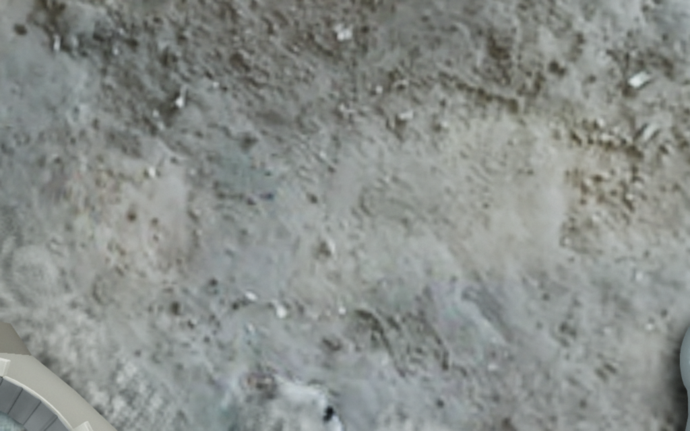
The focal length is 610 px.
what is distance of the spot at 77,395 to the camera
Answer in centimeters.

23.8

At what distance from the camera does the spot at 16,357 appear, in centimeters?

23.0

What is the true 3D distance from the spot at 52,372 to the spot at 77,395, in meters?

0.014

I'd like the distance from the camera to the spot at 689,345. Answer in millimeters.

229

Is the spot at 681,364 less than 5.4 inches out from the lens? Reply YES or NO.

NO

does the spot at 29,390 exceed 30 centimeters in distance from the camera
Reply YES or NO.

NO

